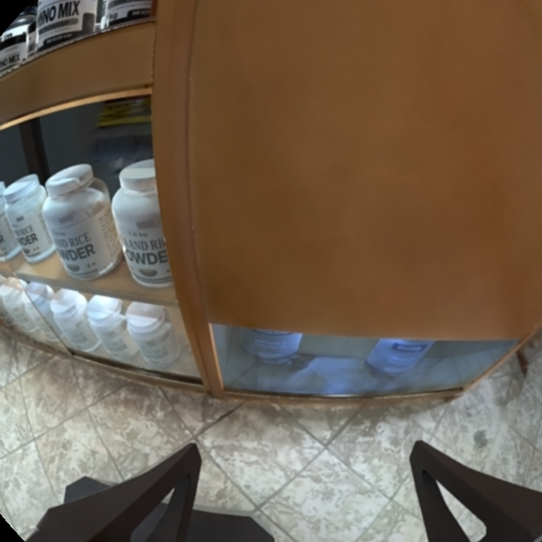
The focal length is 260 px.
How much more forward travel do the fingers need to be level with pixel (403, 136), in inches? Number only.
8.8
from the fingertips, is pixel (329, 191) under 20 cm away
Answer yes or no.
No
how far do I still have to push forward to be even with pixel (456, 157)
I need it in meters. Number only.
0.233
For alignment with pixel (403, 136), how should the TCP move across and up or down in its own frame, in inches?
right 4.9 and up 8.3
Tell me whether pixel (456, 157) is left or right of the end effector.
right
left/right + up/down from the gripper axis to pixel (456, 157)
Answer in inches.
right 8.3 and up 7.8
